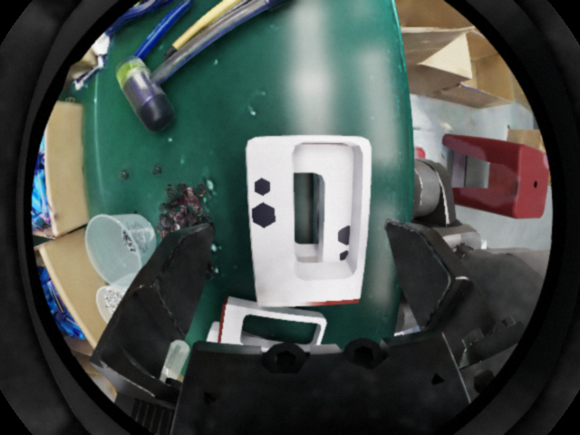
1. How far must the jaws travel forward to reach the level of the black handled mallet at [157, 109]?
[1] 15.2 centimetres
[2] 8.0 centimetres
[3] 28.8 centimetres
[2] 8.0 centimetres
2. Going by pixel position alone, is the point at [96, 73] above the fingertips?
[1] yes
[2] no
[1] yes
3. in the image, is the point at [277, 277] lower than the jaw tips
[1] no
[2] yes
[2] yes
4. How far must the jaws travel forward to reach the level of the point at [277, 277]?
0.7 centimetres
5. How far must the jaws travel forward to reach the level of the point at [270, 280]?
0.7 centimetres
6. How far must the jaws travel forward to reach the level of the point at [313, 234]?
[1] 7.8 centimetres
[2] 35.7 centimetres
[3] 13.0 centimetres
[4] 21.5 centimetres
[1] 7.8 centimetres
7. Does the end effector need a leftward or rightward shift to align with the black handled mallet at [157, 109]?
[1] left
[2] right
[1] left
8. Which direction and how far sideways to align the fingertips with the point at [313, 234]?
1.5 centimetres to the right
